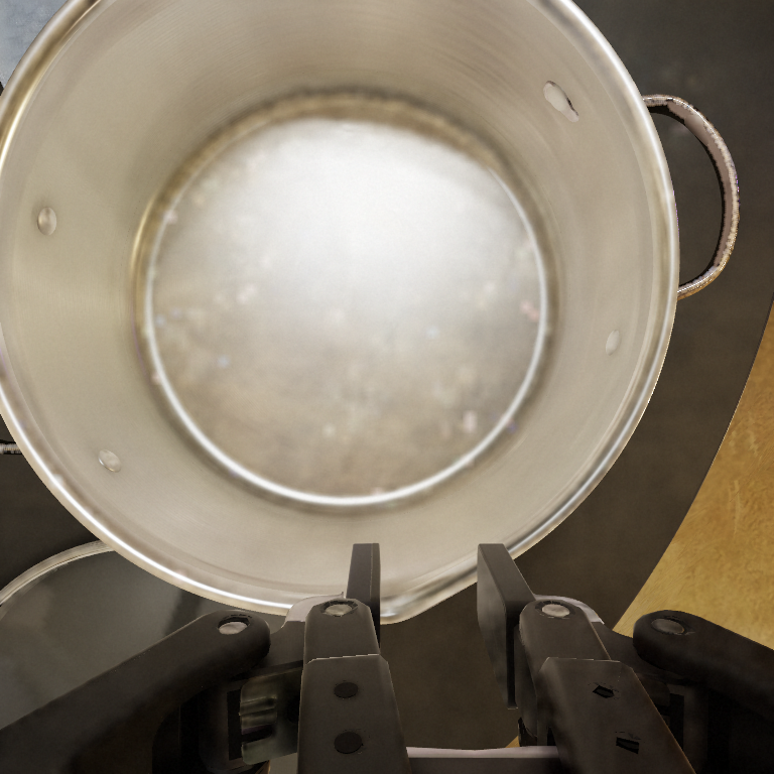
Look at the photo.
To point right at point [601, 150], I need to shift 7.5cm to the right and 14.2cm up.
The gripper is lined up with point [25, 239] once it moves 15.4cm to the left and 10.6cm up.
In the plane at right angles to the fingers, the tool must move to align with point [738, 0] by 18.1cm to the right and 25.4cm up.
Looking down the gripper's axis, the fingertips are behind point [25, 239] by 7.3cm.
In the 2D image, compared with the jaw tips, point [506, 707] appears lower.
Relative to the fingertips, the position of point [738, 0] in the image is higher.
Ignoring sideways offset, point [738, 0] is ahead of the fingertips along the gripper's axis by 16.0cm.
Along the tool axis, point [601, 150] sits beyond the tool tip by 7.7cm.
